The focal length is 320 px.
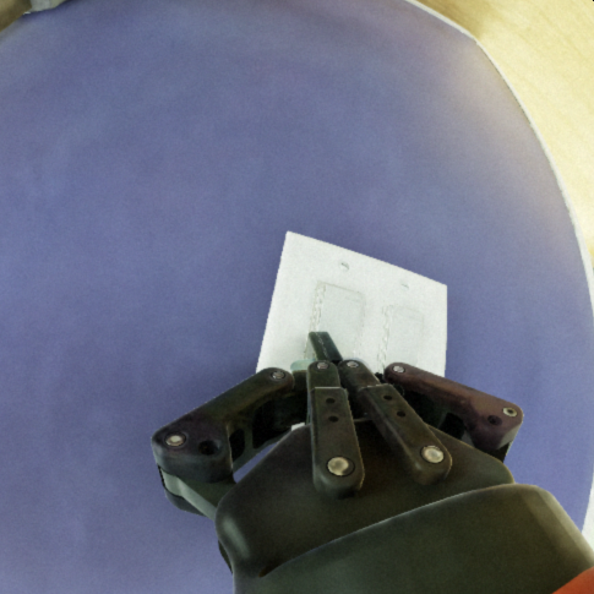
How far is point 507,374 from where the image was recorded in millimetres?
229

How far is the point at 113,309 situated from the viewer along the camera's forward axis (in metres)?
0.155

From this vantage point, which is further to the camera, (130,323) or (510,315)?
(510,315)

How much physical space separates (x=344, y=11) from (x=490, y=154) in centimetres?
37.9

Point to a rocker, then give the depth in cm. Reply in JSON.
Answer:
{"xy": [399, 320], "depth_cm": 19.5}

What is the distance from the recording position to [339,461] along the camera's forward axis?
0.067 meters

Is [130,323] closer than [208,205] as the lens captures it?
Yes

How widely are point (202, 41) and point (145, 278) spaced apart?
0.300 metres

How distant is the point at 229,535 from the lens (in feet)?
0.172

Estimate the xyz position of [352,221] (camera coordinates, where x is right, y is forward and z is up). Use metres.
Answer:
(0.040, 0.224, 0.055)

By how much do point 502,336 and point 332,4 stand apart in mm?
628

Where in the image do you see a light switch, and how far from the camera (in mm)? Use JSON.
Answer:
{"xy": [357, 277], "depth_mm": 200}

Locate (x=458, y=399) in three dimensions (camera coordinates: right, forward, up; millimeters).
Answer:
(59, 100, -36)

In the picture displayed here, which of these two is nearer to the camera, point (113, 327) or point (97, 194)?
point (113, 327)

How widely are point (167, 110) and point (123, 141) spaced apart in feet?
0.158

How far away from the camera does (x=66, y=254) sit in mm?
155

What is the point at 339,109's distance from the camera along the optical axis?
272 mm

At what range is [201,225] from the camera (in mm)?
187

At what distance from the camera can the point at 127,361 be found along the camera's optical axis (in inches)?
5.85
